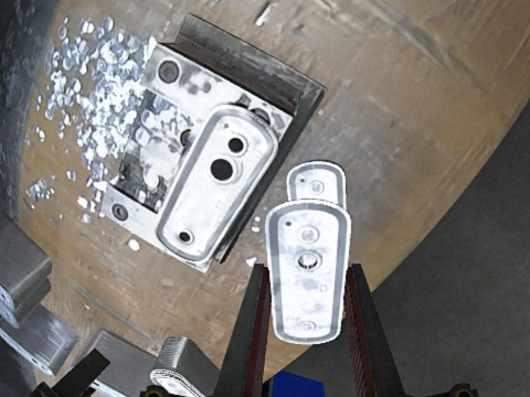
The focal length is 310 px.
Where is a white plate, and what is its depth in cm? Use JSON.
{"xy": [285, 228], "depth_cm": 13.3}
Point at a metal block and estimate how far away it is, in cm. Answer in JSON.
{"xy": [197, 160], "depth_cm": 14.9}
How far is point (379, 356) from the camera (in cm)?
9.0
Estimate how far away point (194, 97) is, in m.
0.140
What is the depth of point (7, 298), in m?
0.173
